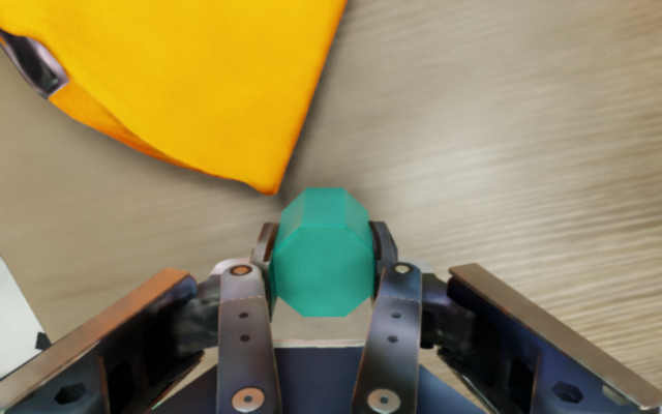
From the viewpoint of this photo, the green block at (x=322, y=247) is 6.2 in away.
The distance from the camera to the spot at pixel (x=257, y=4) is 6.3 in.
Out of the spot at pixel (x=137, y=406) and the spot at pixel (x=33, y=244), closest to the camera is the spot at pixel (x=137, y=406).
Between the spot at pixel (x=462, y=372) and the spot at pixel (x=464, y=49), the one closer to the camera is the spot at pixel (x=462, y=372).
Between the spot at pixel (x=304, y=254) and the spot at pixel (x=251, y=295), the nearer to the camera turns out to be the spot at pixel (x=251, y=295).
